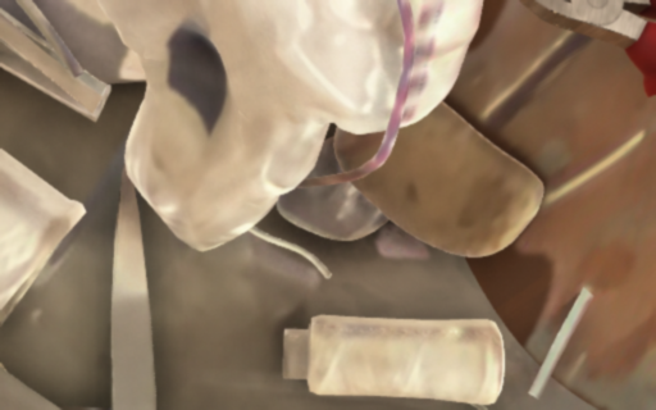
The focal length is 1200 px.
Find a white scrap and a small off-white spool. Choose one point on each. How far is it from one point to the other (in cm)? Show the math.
White scrap: at (554, 358), depth ~ 47.1 cm
Small off-white spool: at (346, 369), depth ~ 43.4 cm
Gap across the image ~ 8.2 cm
Depth gap = 47.1 - 43.4 = 3.7 cm
Straight-line distance = sqrt(gap across the image**2 + depth gap**2) = sqrt(8.2**2 + 3.7**2) = 9.0 cm
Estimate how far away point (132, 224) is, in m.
0.439
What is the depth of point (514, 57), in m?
0.500
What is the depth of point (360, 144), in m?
0.454
